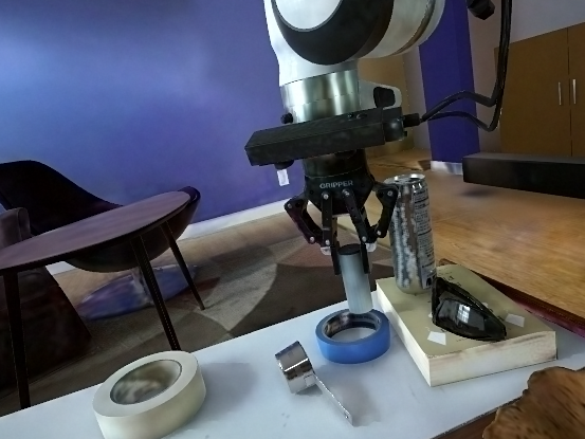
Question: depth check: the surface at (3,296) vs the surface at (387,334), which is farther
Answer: The surface at (3,296)

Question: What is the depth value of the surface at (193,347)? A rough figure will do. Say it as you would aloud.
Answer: One hundred forty-two centimetres

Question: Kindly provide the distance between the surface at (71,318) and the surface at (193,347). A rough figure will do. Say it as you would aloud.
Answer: Forty-six centimetres

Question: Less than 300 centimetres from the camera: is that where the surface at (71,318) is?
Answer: Yes

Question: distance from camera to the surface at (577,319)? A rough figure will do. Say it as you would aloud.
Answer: Forty-five centimetres

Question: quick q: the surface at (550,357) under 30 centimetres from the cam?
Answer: No

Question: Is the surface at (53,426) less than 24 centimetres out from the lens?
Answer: No

